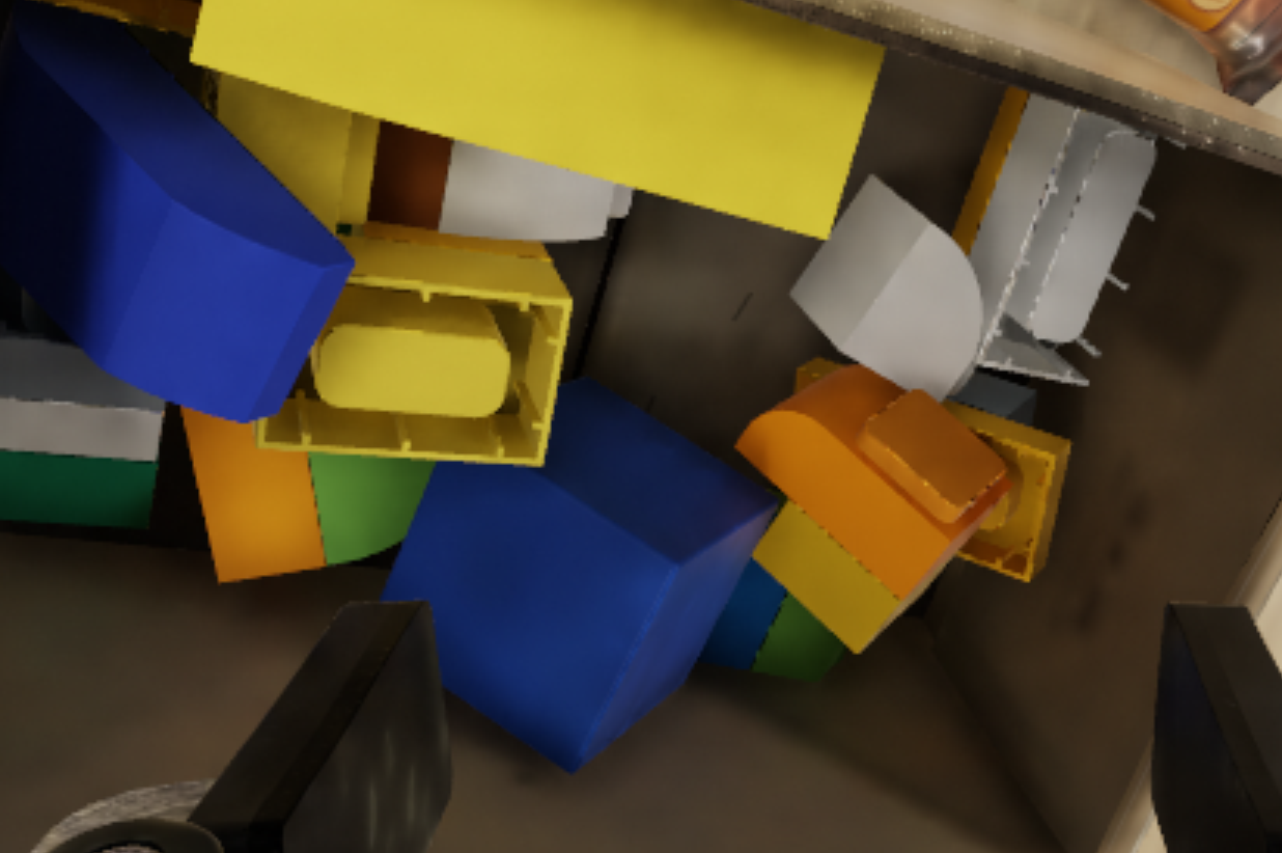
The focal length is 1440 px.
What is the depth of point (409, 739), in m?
0.125
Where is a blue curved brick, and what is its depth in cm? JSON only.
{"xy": [51, 188], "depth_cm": 20.3}
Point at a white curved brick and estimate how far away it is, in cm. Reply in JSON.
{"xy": [863, 269], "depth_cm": 30.3}
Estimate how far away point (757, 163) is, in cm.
21.8
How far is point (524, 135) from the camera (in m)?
0.207
